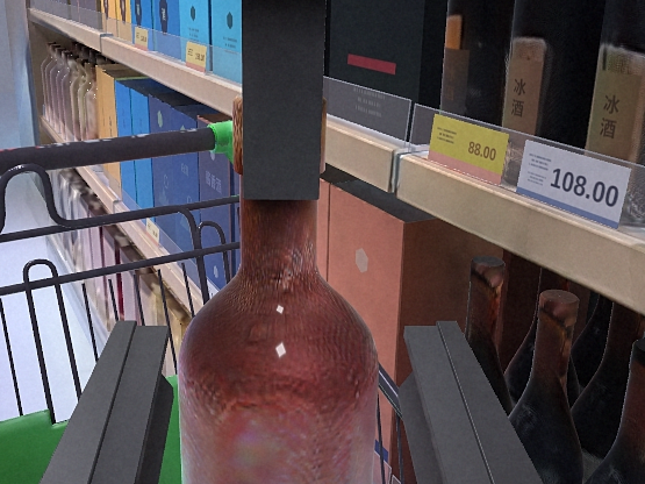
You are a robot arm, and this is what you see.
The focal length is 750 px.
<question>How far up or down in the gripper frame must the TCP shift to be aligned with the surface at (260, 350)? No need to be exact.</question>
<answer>3 cm down</answer>
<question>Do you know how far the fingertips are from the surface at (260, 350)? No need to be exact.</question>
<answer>6 cm</answer>
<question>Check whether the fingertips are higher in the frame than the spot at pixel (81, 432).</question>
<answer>yes</answer>
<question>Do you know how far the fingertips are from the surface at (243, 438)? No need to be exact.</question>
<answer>7 cm</answer>
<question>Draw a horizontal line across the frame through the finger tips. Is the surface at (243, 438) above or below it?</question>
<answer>below</answer>
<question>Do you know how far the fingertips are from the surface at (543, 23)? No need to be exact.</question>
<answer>42 cm</answer>
